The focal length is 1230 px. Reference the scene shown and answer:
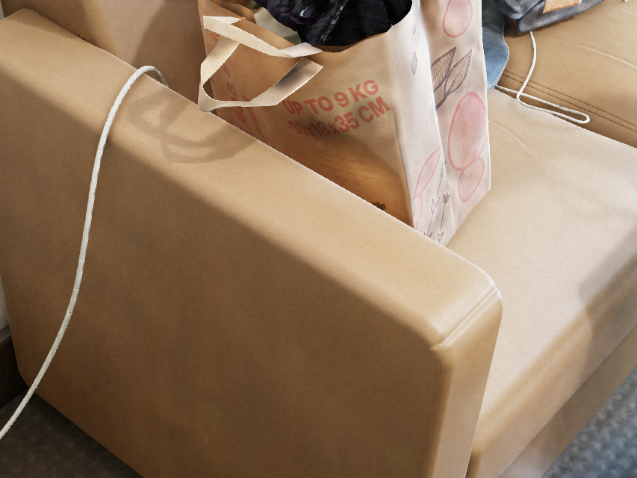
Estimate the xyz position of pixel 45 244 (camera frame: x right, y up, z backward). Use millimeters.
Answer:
(-346, -7, -1554)

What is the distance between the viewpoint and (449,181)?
4.827ft

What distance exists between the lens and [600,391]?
1796 millimetres

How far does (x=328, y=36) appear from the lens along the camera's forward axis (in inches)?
53.72

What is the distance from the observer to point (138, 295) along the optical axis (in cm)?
146.0

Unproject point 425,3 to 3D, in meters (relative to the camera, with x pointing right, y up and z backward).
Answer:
(0.113, 0.250, -1.299)

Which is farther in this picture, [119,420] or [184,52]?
[119,420]

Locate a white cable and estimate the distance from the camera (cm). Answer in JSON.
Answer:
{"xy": [534, 57], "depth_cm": 185.2}

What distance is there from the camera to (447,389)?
1.169m

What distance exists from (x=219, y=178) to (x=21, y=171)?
34.7 centimetres

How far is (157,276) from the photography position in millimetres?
1405

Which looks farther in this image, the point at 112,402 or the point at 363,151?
the point at 112,402

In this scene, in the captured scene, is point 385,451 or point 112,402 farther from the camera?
point 112,402

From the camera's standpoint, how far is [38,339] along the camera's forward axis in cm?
173.1

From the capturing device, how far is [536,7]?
6.121 ft

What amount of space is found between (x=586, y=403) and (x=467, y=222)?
0.384m

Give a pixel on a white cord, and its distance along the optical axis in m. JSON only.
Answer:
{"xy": [128, 85], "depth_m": 1.339}

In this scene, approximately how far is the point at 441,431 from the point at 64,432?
0.841m

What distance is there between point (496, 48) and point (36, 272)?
0.769 metres
